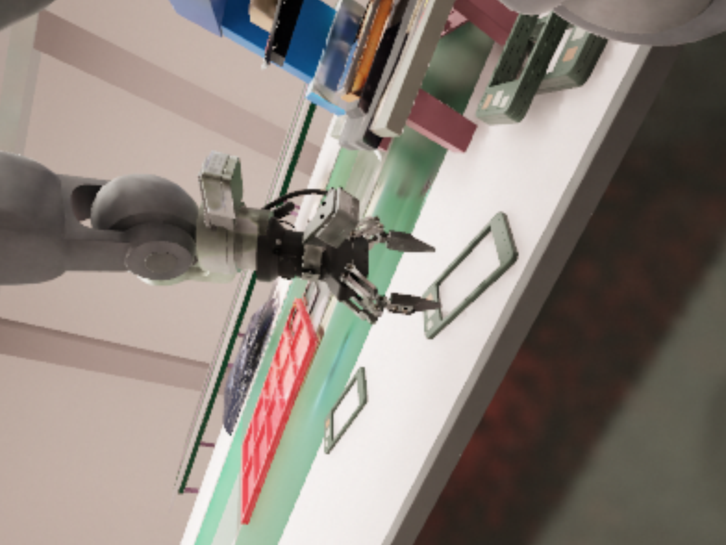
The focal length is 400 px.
[request] Can you tell me whether the orange fixture at 382,38 or the red tray at 287,371 is closer to the camera? Return JSON.
[reply] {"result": "orange fixture"}
[request] Identify whichever of the spot at 397,202 and the spot at 621,201 lies farther from the camera. Return JSON.
[reply] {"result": "spot at 621,201"}
[request] the depth at the spot at 260,462 in mm? Return JSON.
[reply] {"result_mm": 1140}
[request] i need the depth for the spot at 25,60
(Unit: mm) Return JSON.
[reply] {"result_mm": 1305}
[request] The spot at 423,119 is how far from the camera in mm? Return JSON.
[reply] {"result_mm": 571}
[request] What distance is the spot at 237,253 from the camera at in mm? Return JSON.
[reply] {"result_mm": 422}
